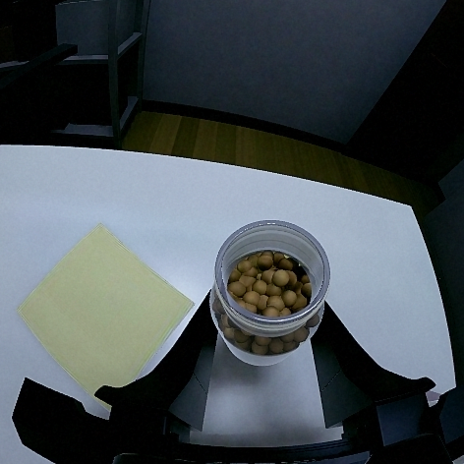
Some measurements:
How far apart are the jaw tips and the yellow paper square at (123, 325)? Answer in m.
Approx. 0.122 m.
